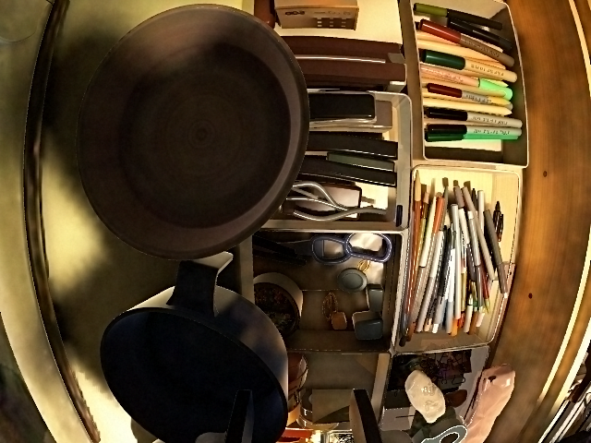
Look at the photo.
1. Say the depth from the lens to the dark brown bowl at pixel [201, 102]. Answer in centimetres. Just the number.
14.4
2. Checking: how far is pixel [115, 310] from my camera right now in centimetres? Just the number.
17.6
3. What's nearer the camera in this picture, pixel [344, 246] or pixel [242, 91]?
pixel [242, 91]
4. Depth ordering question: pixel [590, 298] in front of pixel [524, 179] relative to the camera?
Yes
